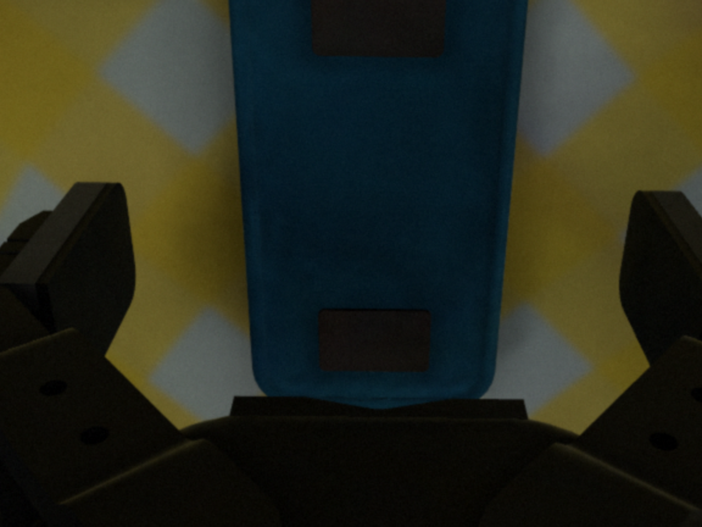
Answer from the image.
**What's the z-distance of the spot at pixel (322, 254) from the camera? [millimetres] Just the number.**
183

**Pick the farther one: the spot at pixel (541, 142) or the spot at pixel (673, 419).**
spot at pixel (541, 142)

**What's the camera depth reading for the spot at pixel (639, 118)? [millimetres] Just the number.**
191

**Next, the distance between the spot at pixel (322, 254) and the spot at pixel (584, 442). [millimetres] Just the number.**
112

**closer to camera: the spot at pixel (584, 442) or the spot at pixel (689, 56)?**
spot at pixel (584, 442)

**Along the viewing direction, how far away is the spot at pixel (178, 118)? [millimetres] Just the number.**
194

